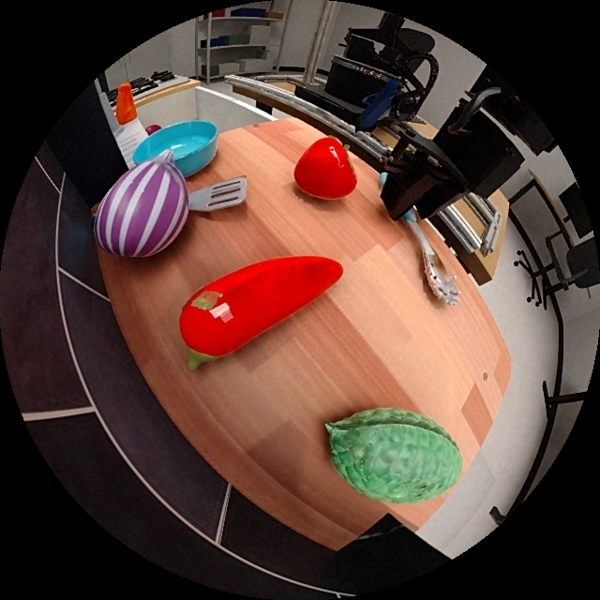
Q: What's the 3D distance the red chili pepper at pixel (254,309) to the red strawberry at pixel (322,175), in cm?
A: 9.1 cm.
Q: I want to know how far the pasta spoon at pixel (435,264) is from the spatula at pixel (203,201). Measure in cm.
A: 17.2 cm.
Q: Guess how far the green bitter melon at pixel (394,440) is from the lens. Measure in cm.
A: 5.8 cm.
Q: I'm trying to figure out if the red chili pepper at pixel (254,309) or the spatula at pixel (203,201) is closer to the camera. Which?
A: The red chili pepper.
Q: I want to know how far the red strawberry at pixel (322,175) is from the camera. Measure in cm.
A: 11.0 cm.
